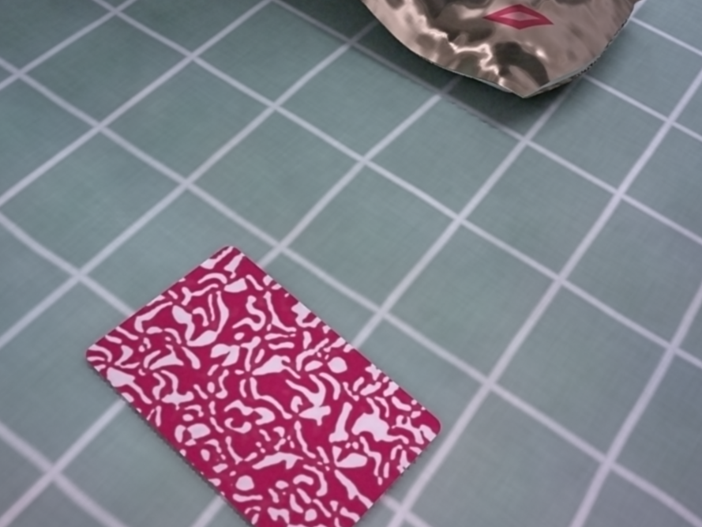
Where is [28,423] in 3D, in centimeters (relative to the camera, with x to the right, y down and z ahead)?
(-8.5, 4.2, 21.2)

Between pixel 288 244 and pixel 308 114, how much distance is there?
2.26 inches

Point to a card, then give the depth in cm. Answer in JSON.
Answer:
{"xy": [234, 326], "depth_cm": 23.4}

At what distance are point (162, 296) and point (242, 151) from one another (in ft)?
0.21

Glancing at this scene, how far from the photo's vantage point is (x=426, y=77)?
1.013 feet

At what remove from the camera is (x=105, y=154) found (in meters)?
0.27

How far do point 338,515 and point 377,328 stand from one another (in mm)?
59

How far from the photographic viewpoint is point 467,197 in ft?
0.91

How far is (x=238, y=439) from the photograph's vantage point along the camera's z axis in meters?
0.21

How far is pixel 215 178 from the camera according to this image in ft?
0.88

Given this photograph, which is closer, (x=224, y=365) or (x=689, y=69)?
(x=224, y=365)

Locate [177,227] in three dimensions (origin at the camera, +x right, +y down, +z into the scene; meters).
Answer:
(-0.055, -0.011, 0.255)

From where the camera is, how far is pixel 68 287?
0.779ft

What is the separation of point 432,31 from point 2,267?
169 mm

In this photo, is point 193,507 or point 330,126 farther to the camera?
point 330,126

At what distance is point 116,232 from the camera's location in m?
0.25

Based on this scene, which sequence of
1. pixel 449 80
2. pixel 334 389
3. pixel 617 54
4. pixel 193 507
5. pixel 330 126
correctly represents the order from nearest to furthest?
pixel 193 507
pixel 334 389
pixel 330 126
pixel 449 80
pixel 617 54

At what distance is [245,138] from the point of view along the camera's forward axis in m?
0.28
